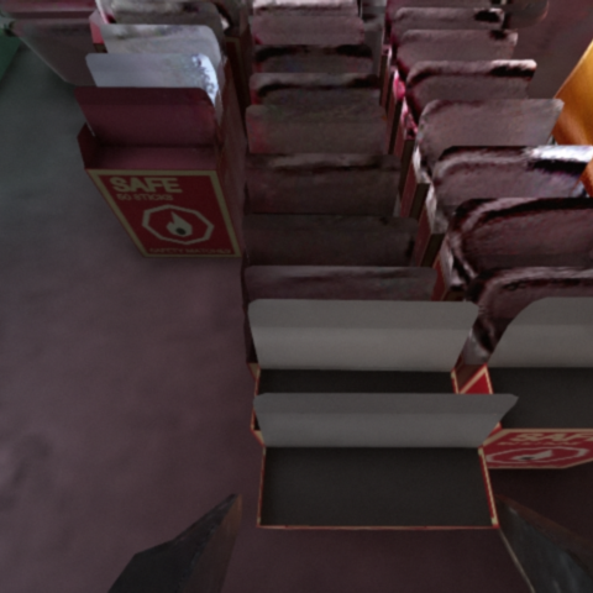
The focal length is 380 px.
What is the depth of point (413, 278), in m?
0.118
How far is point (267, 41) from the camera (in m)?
0.206
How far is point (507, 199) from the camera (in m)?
0.127
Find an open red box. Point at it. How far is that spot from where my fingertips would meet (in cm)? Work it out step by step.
Where the fingertips would meet: pixel (364, 496), depth ≈ 10.9 cm
Open red box: pixel (394, 455), depth ≈ 10.2 cm
Forward = object depth - fingertip depth = 10.2 - 10.9 = -0.7 cm
Right of the fingertips ≈ 0.7 cm
Down from the fingertips ≈ -1.5 cm
Distance = sqrt(forward^2 + right^2 + down^2) = sqrt((-0.7)^2 + 0.7^2 + (-1.5)^2) = 1.8 cm
